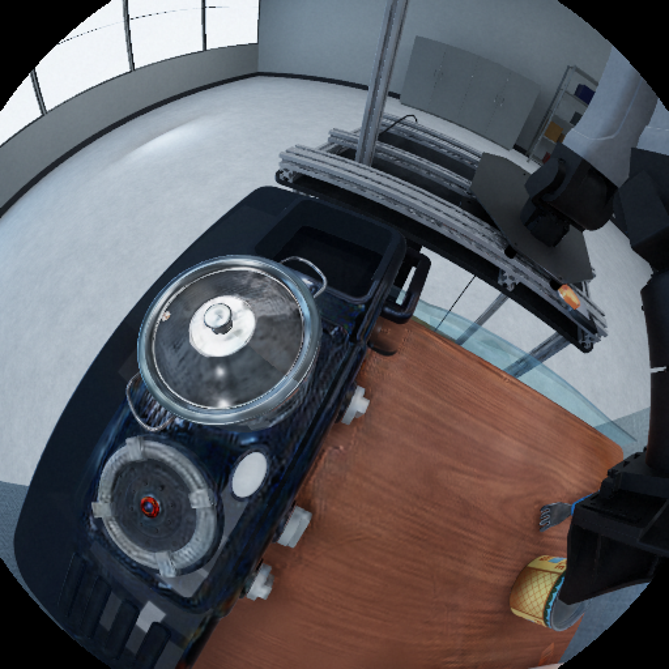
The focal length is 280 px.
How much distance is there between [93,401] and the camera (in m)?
0.137

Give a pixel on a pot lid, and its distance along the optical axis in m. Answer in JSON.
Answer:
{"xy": [220, 311], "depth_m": 0.123}

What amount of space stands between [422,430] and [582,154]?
0.940ft

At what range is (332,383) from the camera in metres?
0.168

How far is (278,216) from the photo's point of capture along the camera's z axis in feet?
0.779

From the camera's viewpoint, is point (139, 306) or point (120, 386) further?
point (139, 306)

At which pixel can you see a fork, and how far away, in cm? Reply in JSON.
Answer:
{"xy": [563, 511], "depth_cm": 16.4}

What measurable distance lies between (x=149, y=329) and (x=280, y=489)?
112 mm

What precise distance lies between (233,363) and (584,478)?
35.7 cm

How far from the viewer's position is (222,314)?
12.2 centimetres

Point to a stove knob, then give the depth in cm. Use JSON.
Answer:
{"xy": [289, 536], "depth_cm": 13.0}

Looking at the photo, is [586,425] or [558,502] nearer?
[558,502]

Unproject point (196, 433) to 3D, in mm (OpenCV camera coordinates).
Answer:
(-82, 59, 144)

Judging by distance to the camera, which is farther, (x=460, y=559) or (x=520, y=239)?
(x=520, y=239)

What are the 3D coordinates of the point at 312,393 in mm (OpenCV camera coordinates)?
(-13, 36, 165)

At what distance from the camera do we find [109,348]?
6.19 inches

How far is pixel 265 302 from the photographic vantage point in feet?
0.460

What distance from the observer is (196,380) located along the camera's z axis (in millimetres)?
117

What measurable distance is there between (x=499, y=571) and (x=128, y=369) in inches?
13.11

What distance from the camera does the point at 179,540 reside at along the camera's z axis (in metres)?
0.109

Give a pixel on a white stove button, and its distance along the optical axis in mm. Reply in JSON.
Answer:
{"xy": [243, 474], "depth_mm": 134}
